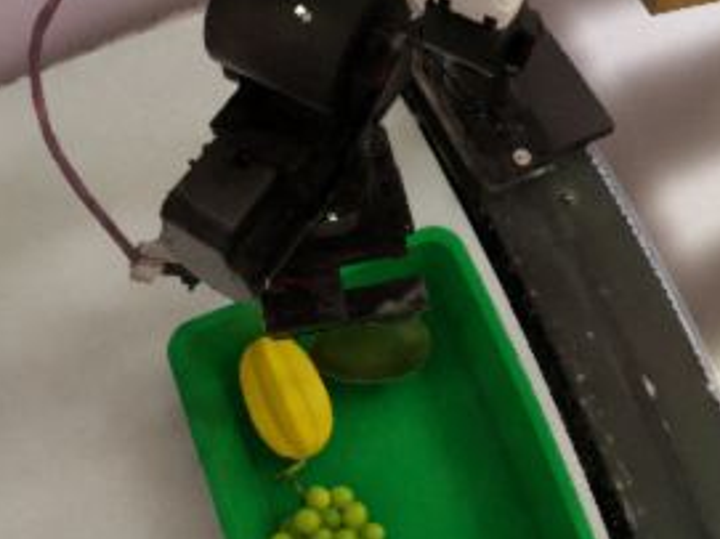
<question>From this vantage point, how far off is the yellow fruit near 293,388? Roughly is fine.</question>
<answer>22 in.</answer>
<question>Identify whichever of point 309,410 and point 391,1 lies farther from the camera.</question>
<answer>Point 309,410.</answer>
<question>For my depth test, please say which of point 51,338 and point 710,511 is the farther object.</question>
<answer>Point 51,338.</answer>
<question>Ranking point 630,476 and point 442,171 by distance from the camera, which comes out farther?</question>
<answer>Point 442,171.</answer>
